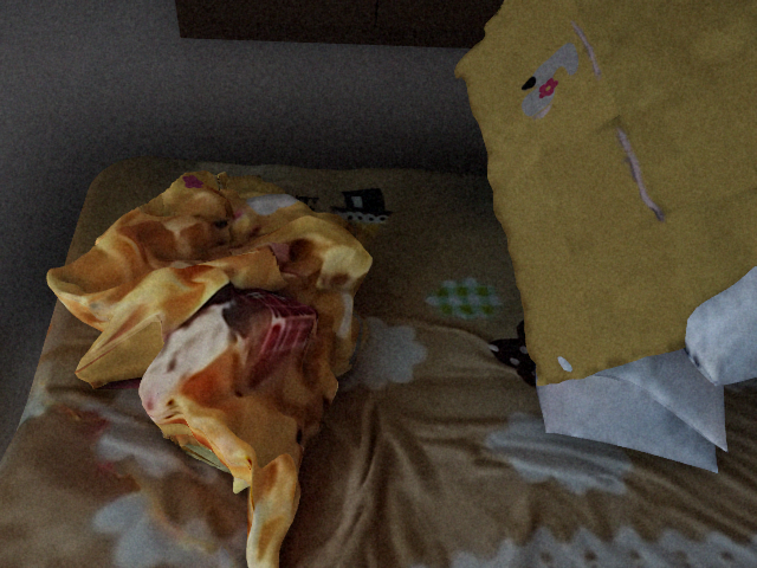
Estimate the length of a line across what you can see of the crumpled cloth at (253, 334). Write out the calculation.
True size: about 35.3 cm
Opposite edges: (112, 304), (347, 355)
Size in the image = sqrt((347 - 112)^2 + (355 - 304)^2) = 240 px
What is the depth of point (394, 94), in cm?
213.8
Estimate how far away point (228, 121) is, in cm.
199.9
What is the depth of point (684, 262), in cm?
89.7
